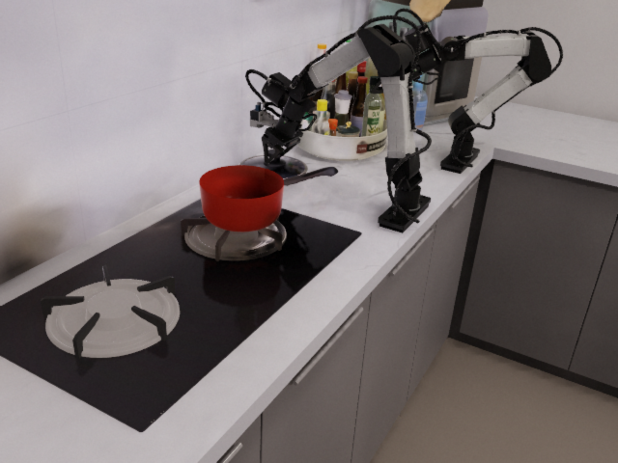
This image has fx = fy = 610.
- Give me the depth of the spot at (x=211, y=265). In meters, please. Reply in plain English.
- That's 1.29 m.
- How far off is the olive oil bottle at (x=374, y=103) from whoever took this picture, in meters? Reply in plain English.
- Looks like 1.82 m.
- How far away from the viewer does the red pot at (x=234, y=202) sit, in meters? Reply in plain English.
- 1.28 m, roughly.
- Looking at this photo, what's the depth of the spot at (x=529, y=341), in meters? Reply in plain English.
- Somewhere near 2.31 m.
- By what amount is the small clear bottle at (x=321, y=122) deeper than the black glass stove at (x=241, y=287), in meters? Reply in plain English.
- 0.60 m, approximately.
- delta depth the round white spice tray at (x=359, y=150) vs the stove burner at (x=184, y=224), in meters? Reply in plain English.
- 0.45 m more distance.
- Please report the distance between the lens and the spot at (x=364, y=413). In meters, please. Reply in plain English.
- Close to 1.64 m.
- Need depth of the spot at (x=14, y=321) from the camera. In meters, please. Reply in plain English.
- The depth is 1.09 m.
